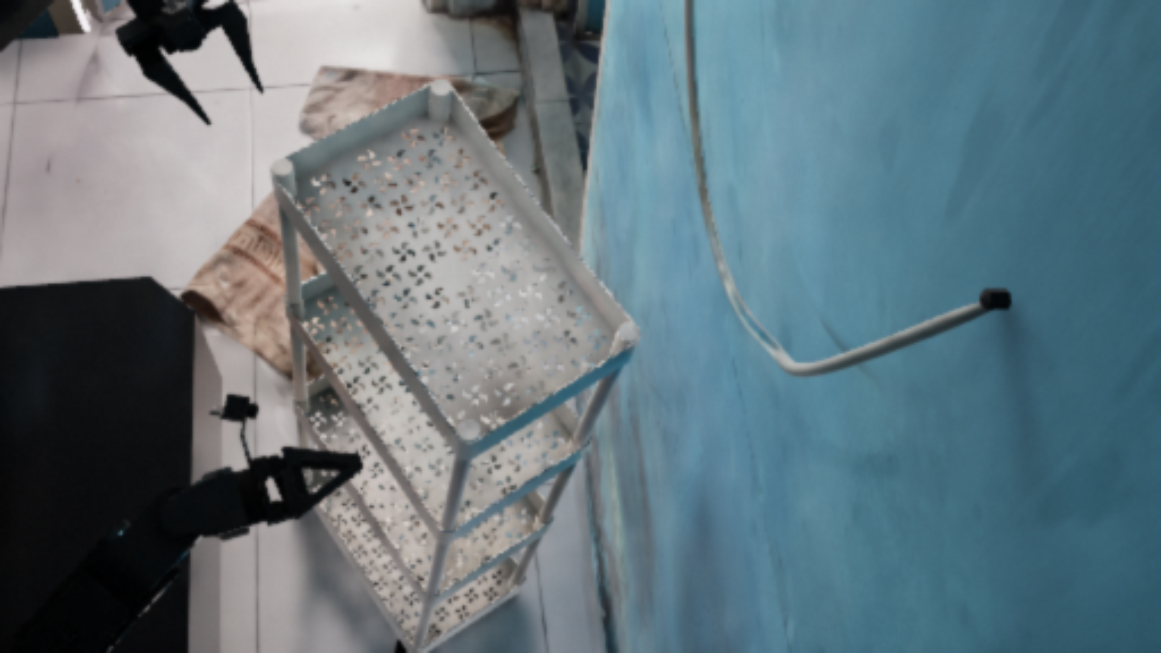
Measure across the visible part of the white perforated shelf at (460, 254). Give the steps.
Real size ≈ 19.5 cm
Edges: (363, 323), (537, 201)
Size in pixels = √((537 − 363)² + (323 − 201)²) = 213 px
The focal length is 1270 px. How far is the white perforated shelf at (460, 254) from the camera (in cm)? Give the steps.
Distance from the camera = focal length × real size / size in pixels = 1270 × 19.5 / 213 = 116.3 cm
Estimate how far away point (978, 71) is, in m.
0.487
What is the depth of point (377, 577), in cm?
179.4
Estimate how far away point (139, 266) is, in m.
2.056
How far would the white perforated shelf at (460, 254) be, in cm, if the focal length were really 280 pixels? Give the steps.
Distance from the camera = focal length × real size / size in pixels = 280 × 19.5 / 213 = 25.6 cm
